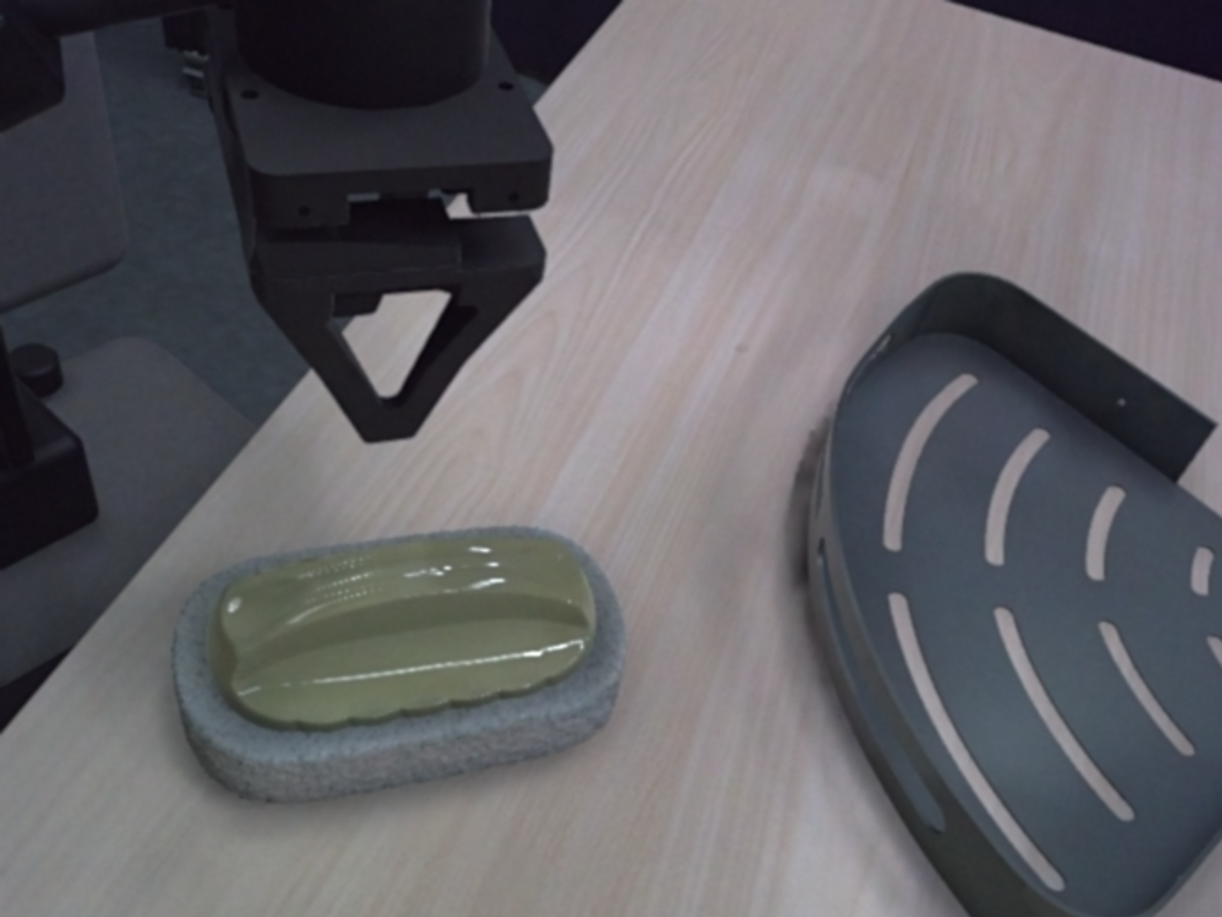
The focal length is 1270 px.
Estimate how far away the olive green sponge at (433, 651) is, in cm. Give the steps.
Physical span ≈ 13.3 cm
Opposite edges: (176, 700), (623, 616)
Span in pixels = √((623 − 176)² + (700 − 616)²) = 455 px
Distance = focal length × physical span ÷ span in pixels = 1270 × 13.3 ÷ 455 = 37.1 cm
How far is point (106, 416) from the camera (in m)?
1.032
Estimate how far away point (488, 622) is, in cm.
37.7
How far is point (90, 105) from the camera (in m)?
0.625
